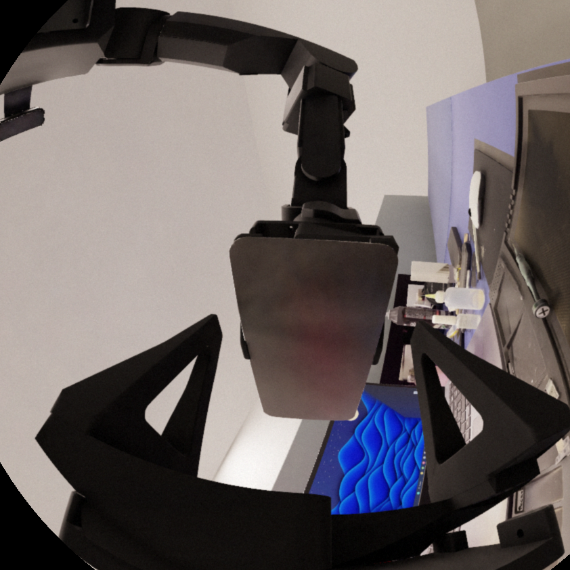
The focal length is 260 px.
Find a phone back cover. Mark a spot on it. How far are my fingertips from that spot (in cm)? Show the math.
Where the fingertips would meet: at (316, 330), depth ~ 11.2 cm
Phone back cover: at (289, 316), depth ~ 11.3 cm
Forward = object depth - fingertip depth = 11.3 - 11.2 = 0.1 cm
Right of the fingertips ~ -1.2 cm
Down from the fingertips ~ -0.6 cm
Distance = sqrt(forward**2 + right**2 + down**2) = sqrt(0.1**2 + (-1.2)**2 + (-0.6)**2) = 1.3 cm
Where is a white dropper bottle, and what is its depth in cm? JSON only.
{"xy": [451, 296], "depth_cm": 39.2}
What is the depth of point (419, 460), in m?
0.35
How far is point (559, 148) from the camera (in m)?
0.13
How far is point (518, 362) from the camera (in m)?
0.20
